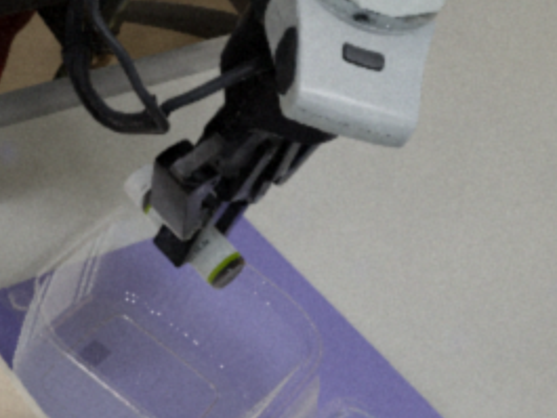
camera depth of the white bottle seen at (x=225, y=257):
1.2 metres.
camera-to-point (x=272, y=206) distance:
1.5 metres.
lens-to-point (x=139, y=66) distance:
1.6 metres.
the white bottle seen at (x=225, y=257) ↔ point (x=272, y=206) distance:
0.3 metres.
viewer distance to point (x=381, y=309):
1.5 metres.
